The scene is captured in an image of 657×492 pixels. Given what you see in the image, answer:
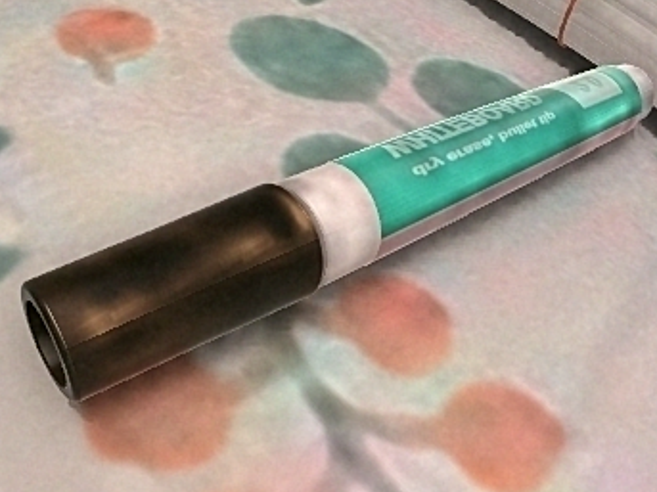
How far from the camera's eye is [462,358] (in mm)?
97

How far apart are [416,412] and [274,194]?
34 mm

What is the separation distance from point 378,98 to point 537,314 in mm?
57

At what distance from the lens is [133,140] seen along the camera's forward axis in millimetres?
115

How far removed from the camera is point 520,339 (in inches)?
4.02

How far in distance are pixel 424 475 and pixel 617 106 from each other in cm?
9.0

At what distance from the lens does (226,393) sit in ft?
0.281

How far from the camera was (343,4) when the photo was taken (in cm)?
16.5

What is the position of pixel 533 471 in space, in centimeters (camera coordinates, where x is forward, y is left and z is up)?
(8.6, -2.7, -3.0)

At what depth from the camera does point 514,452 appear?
88 mm

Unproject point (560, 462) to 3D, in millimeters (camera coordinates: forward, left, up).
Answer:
(88, -31, -29)

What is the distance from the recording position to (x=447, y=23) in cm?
17.0

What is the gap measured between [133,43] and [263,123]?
35 mm

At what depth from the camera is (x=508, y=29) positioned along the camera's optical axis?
177 mm

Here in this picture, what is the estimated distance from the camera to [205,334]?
8.1 cm

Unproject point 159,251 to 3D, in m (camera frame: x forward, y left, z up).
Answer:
(0.078, 0.019, -0.001)
